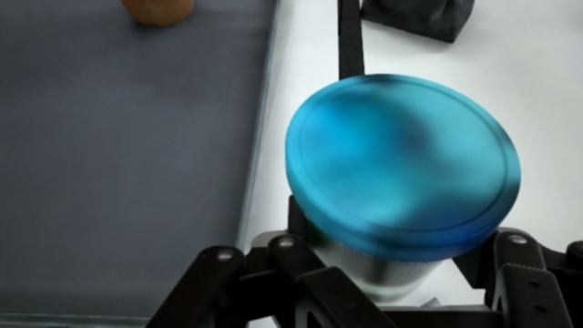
Q1. Estimate the distance that separates pixel [95, 59] and pixel [492, 174]. Use centimeters.
A1. 35.0

Q2. Work out whether pixel [492, 174] or pixel [86, 314] is the more distant one.
A2. pixel [86, 314]

Q3. Pixel [527, 290] is how far from the camera? Use centimeters.
A3. 9.0

Q4. What's the depth to pixel [132, 40]? Use centimeters.
A4. 36.9

Q5. Give me the range from the camera to pixel [95, 59]. Use centimeters.
A5. 35.3

